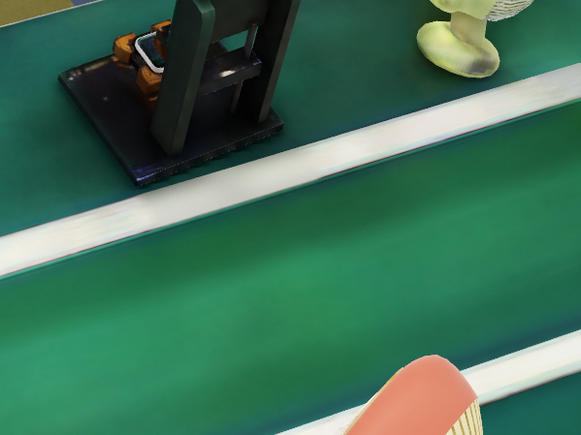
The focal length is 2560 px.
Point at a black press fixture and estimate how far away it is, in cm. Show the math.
Location: (139, 121)
Opposite edges: (106, 147), (297, 9)
Span in pixels = sqrt((297 - 106)^2 + (147 - 9)^2) = 236 px
Actual span: about 24.4 cm
Depth = focal length * actual span / span in pixels = 2560 * 24.4 / 236 = 264.7 cm
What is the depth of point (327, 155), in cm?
264.0
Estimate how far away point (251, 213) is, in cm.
258.5
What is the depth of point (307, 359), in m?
2.484
